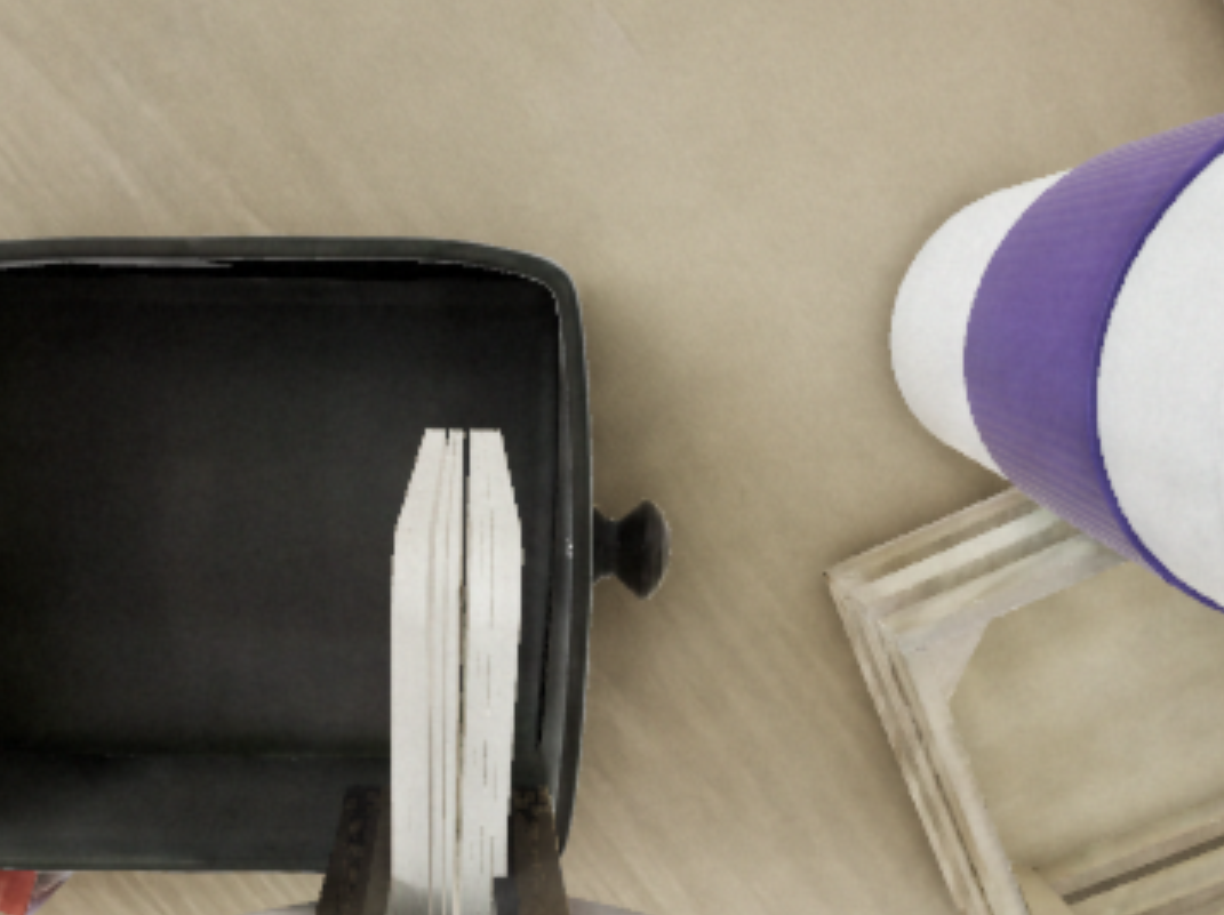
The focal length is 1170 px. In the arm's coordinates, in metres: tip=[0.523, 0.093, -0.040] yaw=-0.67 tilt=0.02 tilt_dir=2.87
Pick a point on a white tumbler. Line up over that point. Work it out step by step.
White tumbler: pixel (1068, 334)
Going straight down, the gripper lands at: (457, 738)
Error right in the image ≈ 0.099 m
Error up in the image ≈ 0.063 m
Image right, in the arm's axes = (cos(yaw), sin(yaw)) = (cos(-0.67), sin(-0.67)) = (0.784, -0.621)
Image up, in the arm's axes = (-sin(yaw), cos(yaw)) = (0.621, 0.784)
Move = error right · image right + error up · image up = 0.099 · (0.784, -0.621) + 0.063 · (0.621, 0.784) = (0.117, -0.012) m
Goal = tip + move = (0.523, 0.093) + (0.117, -0.012) = (0.640, 0.081) m
Length of the move = √(0.117² + (-0.012)²) = 0.118 m
Lined up before the move (within 0.02 m)? 0.118 ≥ 0.02, so no
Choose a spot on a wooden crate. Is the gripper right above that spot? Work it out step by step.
Wooden crate: pixel (1006, 604)
Going straight down, the gripper lands at: (457, 738)
Error right in the image ≈ 0.117 m
Error up in the image ≈ 0.004 m
Image right, in the arm's axes = (cos(yaw), sin(yaw)) = (cos(-0.67), sin(-0.67)) = (0.784, -0.621)
Image up, in the arm's axes = (-sin(yaw), cos(yaw)) = (0.621, 0.784)
Move = error right · image right + error up · image up = 0.117 · (0.784, -0.621) + 0.004 · (0.621, 0.784) = (0.094, -0.070) m
Goal = tip + move = (0.523, 0.093) + (0.094, -0.070) = (0.617, 0.023) m
Length of the move = √(0.094² + (-0.070)²) = 0.117 m
Lined up (within 0.02 m)? 0.117 ≥ 0.02, so no
